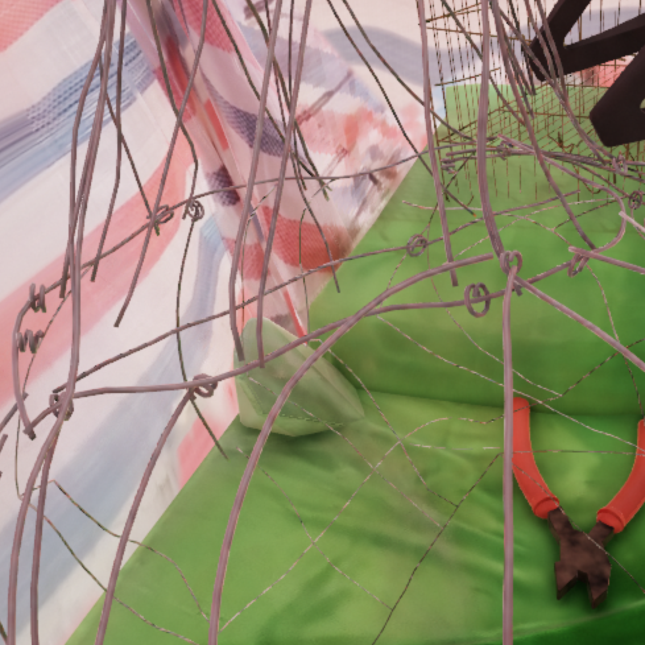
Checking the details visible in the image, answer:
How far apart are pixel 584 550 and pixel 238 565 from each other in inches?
8.39

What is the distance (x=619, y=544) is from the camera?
45.4 cm

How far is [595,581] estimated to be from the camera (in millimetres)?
421

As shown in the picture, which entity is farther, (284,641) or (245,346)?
(245,346)

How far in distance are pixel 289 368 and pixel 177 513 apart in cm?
12.8

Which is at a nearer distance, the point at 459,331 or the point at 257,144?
the point at 257,144

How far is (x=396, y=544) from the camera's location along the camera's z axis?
0.477 metres

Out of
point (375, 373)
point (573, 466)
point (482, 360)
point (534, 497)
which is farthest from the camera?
point (375, 373)

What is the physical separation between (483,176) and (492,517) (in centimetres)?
36.2

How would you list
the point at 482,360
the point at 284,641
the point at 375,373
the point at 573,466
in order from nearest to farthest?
1. the point at 284,641
2. the point at 573,466
3. the point at 482,360
4. the point at 375,373

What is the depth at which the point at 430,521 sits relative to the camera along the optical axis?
489 millimetres

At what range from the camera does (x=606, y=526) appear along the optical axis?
0.454m

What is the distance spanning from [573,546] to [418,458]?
4.94 inches

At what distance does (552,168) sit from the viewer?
32.65 inches

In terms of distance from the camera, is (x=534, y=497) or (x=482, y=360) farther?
(x=482, y=360)

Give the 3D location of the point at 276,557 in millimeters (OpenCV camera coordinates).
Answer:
(-29, 149, 481)

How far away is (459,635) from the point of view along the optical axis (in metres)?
0.415

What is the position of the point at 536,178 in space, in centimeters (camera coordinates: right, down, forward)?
(22.7, -15.2, 81.0)

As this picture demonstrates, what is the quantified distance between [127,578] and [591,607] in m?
0.282

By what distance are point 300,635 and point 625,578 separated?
192mm

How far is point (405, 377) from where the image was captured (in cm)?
59.9

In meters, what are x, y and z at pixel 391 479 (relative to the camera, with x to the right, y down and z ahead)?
(0.048, 0.109, 0.527)

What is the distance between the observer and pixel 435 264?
0.676 meters
